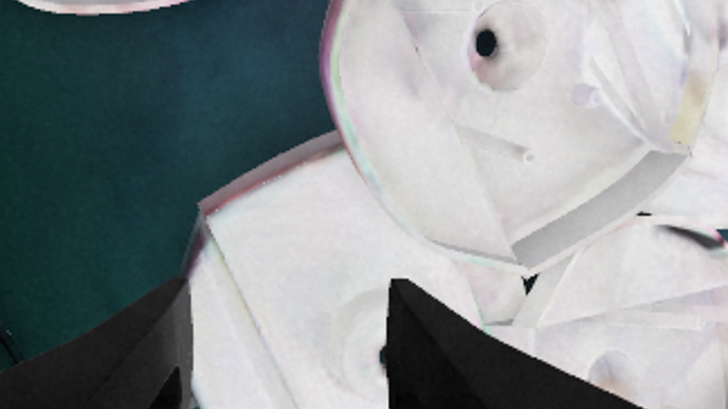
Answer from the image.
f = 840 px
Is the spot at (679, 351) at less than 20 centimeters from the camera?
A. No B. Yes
A
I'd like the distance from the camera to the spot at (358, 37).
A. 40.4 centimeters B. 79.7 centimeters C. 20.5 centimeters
C
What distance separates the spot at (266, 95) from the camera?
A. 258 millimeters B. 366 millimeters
A
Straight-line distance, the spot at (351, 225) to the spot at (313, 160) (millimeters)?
20 millimeters
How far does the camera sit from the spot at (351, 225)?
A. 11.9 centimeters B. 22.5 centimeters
B
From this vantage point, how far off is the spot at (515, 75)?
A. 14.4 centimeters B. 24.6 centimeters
B
